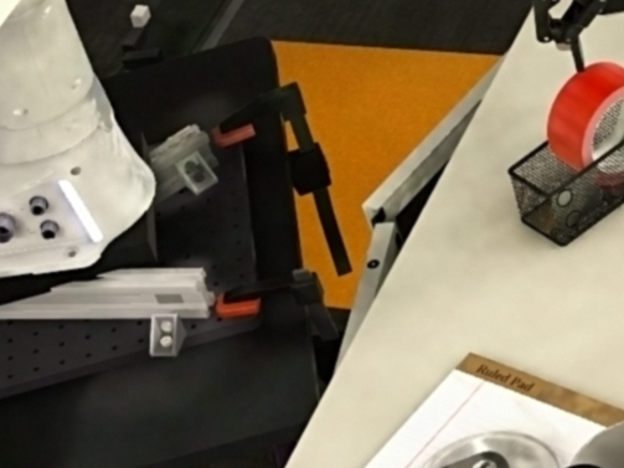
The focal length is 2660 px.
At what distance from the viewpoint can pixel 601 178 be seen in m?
2.343

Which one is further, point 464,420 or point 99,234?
point 99,234

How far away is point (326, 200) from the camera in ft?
9.029

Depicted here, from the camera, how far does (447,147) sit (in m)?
2.618

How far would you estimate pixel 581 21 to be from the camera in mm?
2271

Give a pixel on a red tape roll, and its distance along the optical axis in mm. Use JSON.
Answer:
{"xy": [581, 123], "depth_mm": 2310}

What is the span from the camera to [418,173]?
8.506 feet

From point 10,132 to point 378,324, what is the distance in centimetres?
38.4

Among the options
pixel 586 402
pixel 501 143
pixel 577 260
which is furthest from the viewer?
pixel 501 143

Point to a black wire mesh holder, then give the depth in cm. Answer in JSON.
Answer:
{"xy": [608, 153], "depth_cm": 232.6}

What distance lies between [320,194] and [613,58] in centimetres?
37.5

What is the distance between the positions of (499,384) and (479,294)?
125 millimetres

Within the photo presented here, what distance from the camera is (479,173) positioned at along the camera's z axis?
2452 mm

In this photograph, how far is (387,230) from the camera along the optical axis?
252.7 centimetres

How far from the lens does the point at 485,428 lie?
219.2cm

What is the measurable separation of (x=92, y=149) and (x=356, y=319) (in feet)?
0.947

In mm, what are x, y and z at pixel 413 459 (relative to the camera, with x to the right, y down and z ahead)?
(84, 186, 2189)

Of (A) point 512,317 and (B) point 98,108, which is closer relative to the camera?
(A) point 512,317

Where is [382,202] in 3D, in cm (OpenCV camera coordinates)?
(6.8, -3.0, 256.2)
